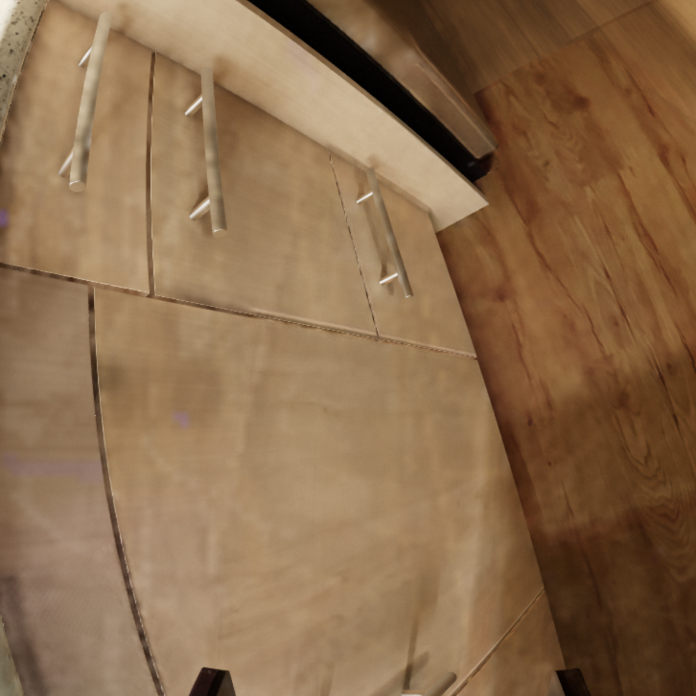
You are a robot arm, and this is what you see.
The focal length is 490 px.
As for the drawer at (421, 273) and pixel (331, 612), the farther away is the drawer at (421, 273).
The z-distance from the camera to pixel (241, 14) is 413 mm.
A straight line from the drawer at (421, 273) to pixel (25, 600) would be 671 mm long.
